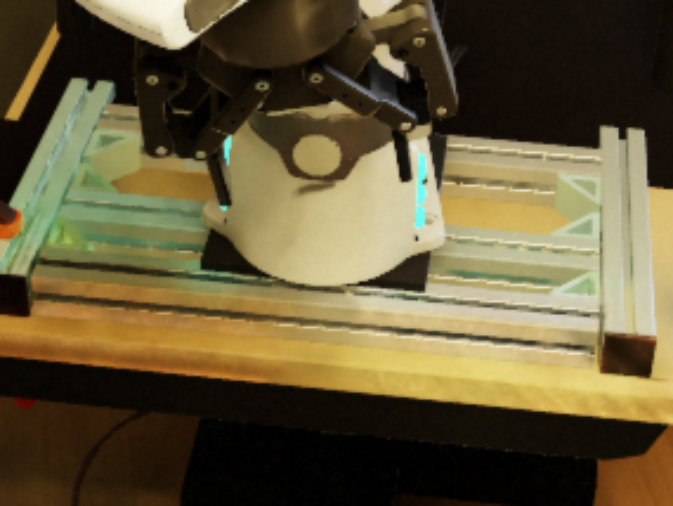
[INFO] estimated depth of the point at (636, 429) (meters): 1.30
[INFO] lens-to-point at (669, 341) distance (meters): 1.32
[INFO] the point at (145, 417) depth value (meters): 2.46
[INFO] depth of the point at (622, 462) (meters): 2.41
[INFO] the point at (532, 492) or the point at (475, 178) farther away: point at (532, 492)
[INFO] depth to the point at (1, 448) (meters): 2.41
